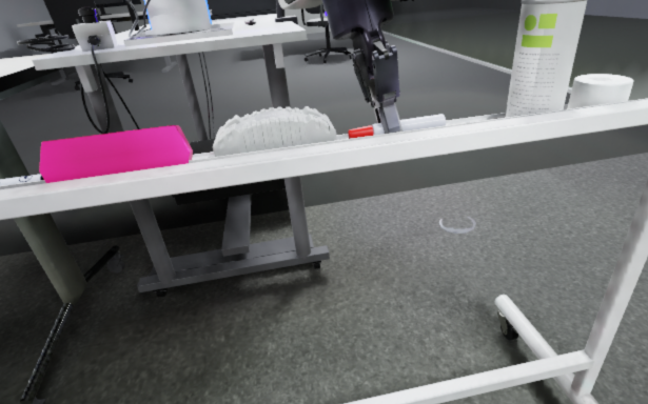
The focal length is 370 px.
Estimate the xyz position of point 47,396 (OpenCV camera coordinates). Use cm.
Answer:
(-68.9, 48.6, 96.5)

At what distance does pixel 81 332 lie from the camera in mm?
1137

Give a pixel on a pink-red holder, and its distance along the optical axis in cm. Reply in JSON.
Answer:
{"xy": [62, 167], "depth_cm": 39.2}

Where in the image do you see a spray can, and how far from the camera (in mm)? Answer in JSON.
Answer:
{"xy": [551, 44], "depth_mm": 408}

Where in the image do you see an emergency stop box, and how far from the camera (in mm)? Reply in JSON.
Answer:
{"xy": [103, 31], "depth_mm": 866}

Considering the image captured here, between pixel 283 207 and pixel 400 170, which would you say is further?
pixel 400 170

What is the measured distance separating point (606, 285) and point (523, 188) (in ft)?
1.973

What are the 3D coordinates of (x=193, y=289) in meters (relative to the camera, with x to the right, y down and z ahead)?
(-0.429, 0.290, 1.253)

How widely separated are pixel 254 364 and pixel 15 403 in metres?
0.590

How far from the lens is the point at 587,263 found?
1.175 meters

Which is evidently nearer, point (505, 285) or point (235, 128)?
point (235, 128)

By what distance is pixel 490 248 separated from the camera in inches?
50.54

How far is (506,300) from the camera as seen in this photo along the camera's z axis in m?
0.947

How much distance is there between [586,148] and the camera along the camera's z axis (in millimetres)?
1887

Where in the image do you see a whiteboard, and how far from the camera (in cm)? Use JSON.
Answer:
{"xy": [347, 153], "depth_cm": 39.8}

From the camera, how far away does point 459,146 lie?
0.415m

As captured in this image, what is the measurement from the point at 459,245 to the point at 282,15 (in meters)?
0.973

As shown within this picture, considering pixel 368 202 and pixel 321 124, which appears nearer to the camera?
pixel 321 124

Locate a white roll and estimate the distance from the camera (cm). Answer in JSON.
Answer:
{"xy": [591, 86], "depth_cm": 45.3}

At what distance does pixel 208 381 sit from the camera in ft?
3.126

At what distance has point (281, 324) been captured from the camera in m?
1.087

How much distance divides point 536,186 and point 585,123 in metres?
1.341
